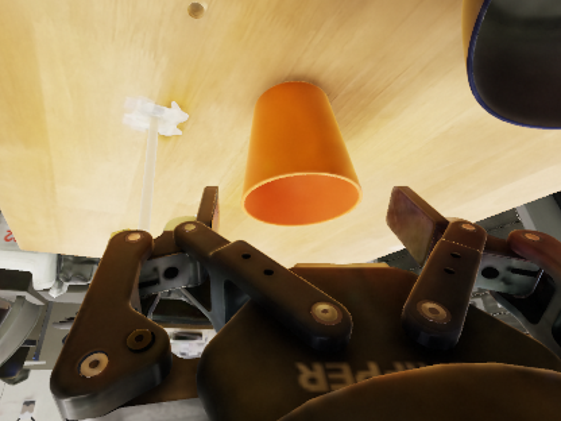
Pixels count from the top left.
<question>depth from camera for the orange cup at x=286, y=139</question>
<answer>0.189 meters.</answer>
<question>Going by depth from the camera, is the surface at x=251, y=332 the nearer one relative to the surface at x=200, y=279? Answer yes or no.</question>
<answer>Yes.</answer>
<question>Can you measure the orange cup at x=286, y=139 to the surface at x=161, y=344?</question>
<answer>0.142 meters.</answer>
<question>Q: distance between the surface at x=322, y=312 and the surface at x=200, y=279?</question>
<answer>0.057 meters.</answer>
